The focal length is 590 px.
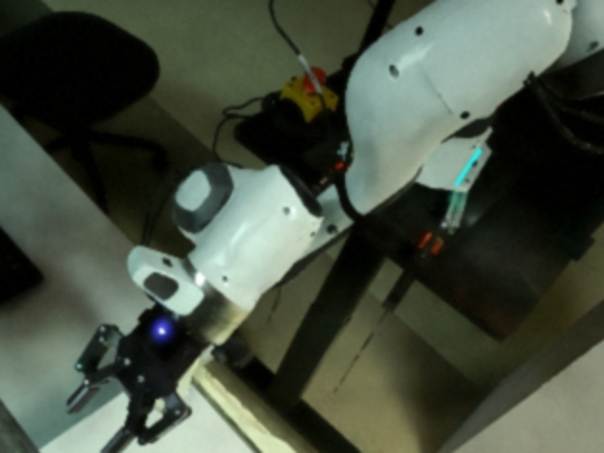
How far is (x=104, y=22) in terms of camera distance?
6.471 ft

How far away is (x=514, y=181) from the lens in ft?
4.003

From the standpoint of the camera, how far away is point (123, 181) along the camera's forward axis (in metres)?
2.153

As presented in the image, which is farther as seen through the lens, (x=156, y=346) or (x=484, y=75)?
(x=156, y=346)

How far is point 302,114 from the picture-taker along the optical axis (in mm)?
1134

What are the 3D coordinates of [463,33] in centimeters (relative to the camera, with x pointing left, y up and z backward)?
(-12.4, 15.2, -51.3)

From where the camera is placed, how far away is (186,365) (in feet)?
1.900

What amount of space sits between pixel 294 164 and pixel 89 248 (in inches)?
16.31

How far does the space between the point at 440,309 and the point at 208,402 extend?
1495 mm

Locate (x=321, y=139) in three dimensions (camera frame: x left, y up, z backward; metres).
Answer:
(-0.028, 0.161, -1.144)

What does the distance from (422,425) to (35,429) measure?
1.305m

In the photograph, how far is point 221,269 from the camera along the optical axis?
22.02 inches

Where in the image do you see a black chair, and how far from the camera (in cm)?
[79, 93], 169.9 cm

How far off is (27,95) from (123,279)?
916 millimetres

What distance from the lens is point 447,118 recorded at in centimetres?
54.5

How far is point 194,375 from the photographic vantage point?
2.654 ft
